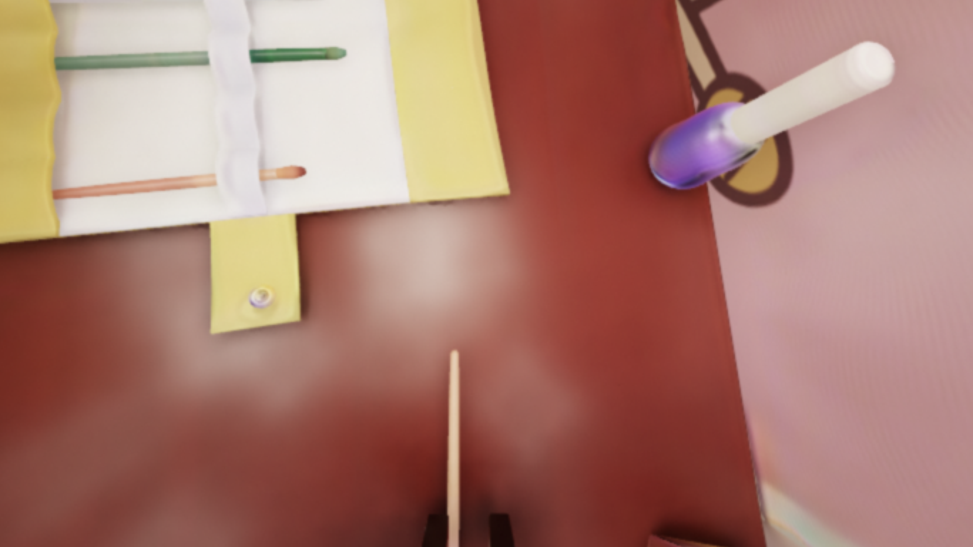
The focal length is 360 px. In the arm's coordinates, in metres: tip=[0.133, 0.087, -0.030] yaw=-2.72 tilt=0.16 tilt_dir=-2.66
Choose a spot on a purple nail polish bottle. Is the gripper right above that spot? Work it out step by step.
Purple nail polish bottle: pixel (671, 157)
Spot straight below the gripper: (462, 510)
Offset right in the image ≈ 0.094 m
Offset up in the image ≈ 0.149 m
Image right, in the arm's axes = (cos(yaw), sin(yaw)) = (cos(-2.72), sin(-2.72)) = (-0.912, -0.409)
Image up, in the arm's axes = (-sin(yaw), cos(yaw)) = (0.409, -0.912)
Move = offset right · image right + offset up · image up = 0.094 · (-0.912, -0.409) + 0.149 · (0.409, -0.912) = (-0.025, -0.174) m
Target = tip + move = (0.133, 0.087) + (-0.025, -0.174) = (0.108, -0.087) m
Distance to move = √((-0.025)² + (-0.174)²) = 0.176 m
Lined up (within 0.02 m)? 0.176 ≥ 0.02, so no
